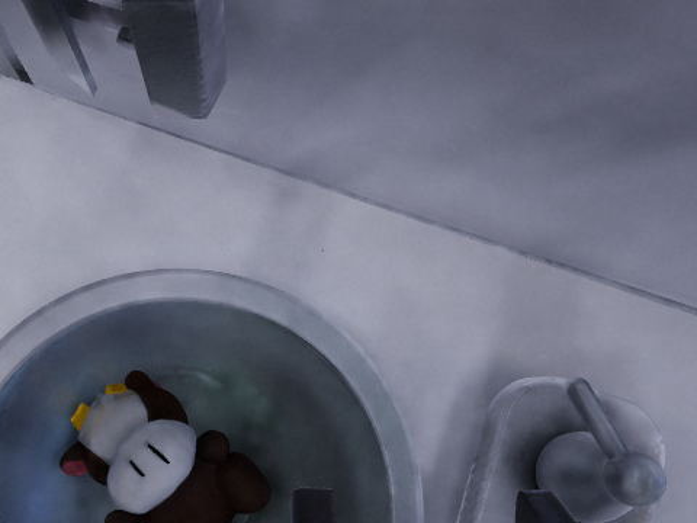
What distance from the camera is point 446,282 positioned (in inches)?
12.52

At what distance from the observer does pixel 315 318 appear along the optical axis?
1.010 feet

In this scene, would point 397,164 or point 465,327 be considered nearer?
point 397,164

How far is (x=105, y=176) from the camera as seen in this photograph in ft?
1.013

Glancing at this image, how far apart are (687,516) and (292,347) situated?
0.493 feet

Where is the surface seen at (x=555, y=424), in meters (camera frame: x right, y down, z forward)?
(0.068, 0.054, 0.294)

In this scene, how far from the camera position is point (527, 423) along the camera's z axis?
0.293 meters

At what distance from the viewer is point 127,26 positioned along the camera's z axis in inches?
9.04

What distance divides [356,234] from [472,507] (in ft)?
0.331

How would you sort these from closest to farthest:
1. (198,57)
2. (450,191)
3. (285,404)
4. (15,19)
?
(198,57), (15,19), (450,191), (285,404)

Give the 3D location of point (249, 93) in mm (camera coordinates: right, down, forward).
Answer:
(-29, -49, 257)

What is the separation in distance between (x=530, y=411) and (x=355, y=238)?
8.4 centimetres

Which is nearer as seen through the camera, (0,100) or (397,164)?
(397,164)

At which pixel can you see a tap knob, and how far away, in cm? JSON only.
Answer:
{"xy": [598, 464], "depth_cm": 26.0}

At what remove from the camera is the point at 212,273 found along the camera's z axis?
306mm

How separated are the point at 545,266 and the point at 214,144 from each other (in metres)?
0.127

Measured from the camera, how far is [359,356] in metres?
0.307

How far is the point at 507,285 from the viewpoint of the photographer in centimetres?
32.1
